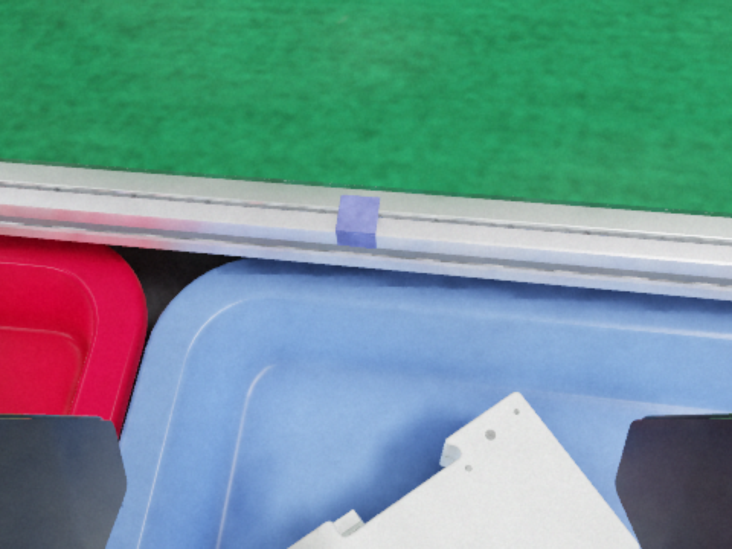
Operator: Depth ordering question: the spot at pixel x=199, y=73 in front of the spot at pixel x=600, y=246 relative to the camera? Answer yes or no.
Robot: no
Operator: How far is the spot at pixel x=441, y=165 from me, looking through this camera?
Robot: 6.9 inches
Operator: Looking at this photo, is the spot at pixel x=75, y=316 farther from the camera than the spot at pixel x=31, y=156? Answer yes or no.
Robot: yes
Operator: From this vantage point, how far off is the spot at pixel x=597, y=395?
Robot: 8.2 inches
